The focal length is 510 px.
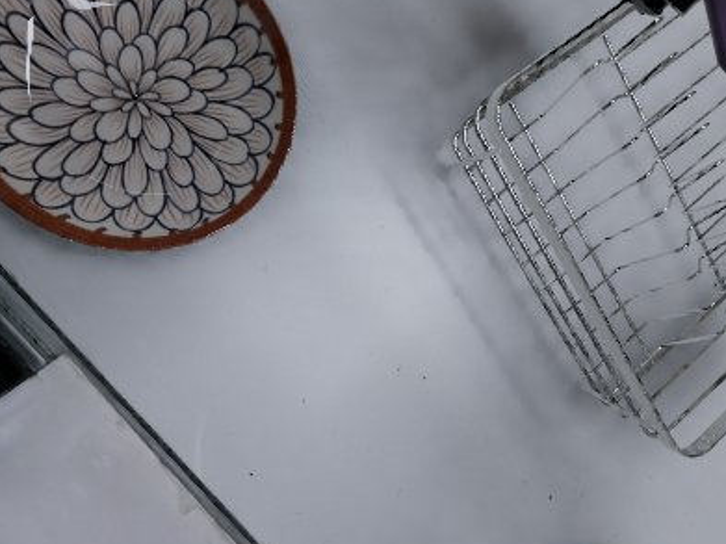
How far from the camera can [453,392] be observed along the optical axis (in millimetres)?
433

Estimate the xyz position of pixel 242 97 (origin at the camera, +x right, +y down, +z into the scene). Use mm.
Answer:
(-85, -122, 367)

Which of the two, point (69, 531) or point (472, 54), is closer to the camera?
point (69, 531)

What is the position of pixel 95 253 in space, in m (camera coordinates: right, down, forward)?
(-0.182, -0.012, 0.350)

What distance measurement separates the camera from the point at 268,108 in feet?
1.19

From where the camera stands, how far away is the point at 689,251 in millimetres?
510

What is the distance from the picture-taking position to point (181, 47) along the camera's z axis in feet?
1.17

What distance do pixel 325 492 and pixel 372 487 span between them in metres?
0.04

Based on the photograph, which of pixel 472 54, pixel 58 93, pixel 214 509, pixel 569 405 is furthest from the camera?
pixel 569 405

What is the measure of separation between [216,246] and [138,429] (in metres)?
0.15

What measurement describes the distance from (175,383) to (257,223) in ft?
0.43

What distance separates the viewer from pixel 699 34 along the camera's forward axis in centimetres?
50.7

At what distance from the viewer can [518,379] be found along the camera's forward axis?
0.45 metres

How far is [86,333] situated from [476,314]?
30.2 centimetres

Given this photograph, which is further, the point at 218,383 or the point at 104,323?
the point at 218,383

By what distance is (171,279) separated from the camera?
36.4cm

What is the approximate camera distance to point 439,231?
1.399 feet
